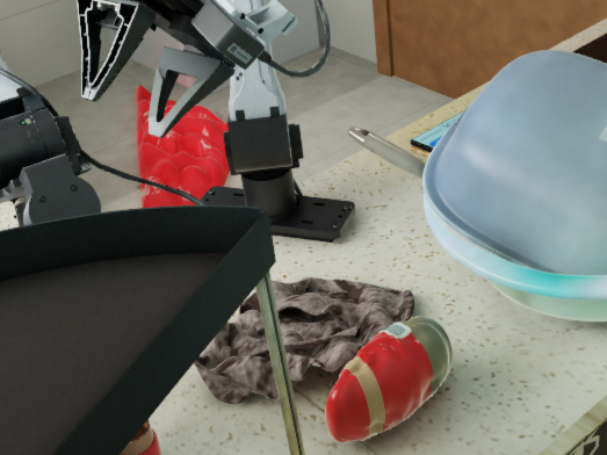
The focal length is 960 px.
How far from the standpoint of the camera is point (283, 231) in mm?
1152

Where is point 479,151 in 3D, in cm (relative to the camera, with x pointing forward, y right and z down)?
(90.6, 16.7, -7.2)

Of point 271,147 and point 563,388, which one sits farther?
point 271,147

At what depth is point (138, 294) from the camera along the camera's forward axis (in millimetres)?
610

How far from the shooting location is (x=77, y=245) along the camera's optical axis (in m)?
0.64

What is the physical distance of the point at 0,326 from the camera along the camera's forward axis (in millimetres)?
598

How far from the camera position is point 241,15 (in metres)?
0.69

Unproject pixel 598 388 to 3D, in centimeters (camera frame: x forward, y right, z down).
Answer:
(89.1, 27.6, 15.0)

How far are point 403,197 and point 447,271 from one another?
6.49 inches

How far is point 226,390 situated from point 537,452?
0.30 m

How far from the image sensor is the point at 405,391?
2.774 ft

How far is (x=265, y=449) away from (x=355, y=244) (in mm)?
329

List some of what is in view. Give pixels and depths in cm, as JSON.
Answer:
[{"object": "grey utensil", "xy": [382, 150], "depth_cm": 100.6}, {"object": "red packet", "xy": [411, 378], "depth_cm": 84.7}]

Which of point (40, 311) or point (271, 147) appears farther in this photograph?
point (271, 147)

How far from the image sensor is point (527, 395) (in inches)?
35.20

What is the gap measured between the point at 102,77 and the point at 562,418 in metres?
0.50

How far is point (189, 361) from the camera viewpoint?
0.56 metres

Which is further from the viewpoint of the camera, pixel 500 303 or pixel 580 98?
pixel 500 303
